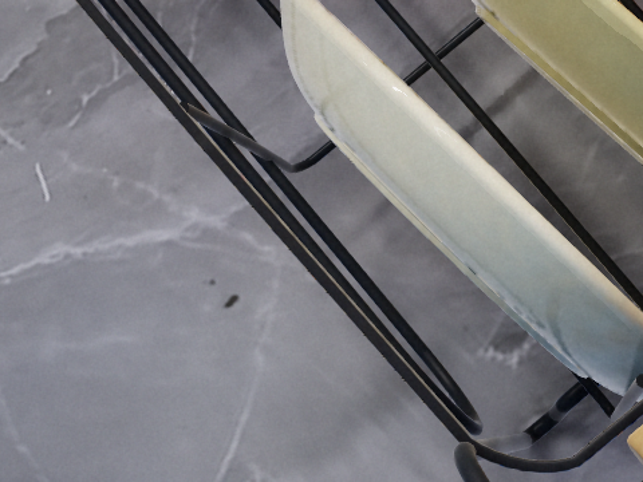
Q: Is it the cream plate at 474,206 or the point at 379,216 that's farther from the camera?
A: the point at 379,216
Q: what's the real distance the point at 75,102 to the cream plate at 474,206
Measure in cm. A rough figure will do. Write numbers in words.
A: twenty-one centimetres
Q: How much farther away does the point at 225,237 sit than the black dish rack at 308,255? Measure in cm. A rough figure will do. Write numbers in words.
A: sixteen centimetres
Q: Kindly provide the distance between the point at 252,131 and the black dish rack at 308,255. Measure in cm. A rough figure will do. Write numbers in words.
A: seventeen centimetres
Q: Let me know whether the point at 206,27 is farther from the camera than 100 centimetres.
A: no
